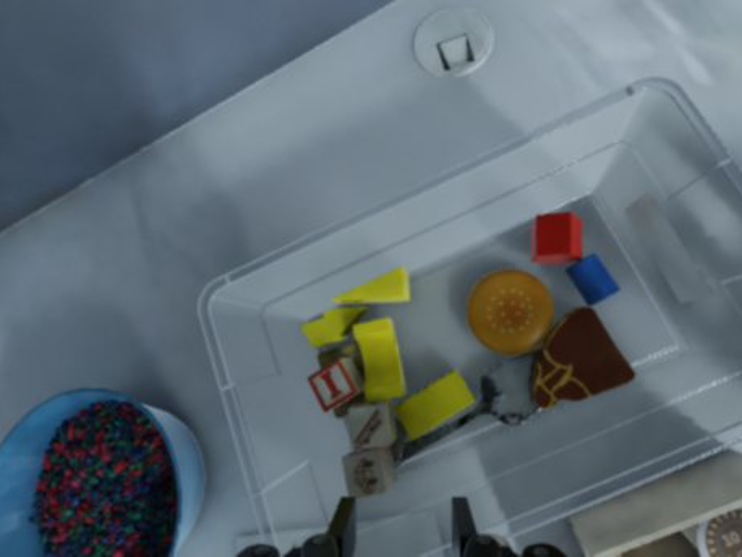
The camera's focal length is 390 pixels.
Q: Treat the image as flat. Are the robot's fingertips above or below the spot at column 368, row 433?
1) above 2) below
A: 2
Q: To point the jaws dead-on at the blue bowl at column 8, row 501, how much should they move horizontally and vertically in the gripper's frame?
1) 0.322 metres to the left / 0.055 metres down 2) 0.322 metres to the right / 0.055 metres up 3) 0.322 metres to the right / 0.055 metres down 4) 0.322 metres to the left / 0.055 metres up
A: 1
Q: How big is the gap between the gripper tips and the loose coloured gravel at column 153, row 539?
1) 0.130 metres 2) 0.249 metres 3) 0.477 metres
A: 2
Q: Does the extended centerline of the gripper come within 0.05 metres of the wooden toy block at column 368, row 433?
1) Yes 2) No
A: 1
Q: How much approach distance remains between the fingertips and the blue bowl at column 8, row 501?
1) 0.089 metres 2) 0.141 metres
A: 2
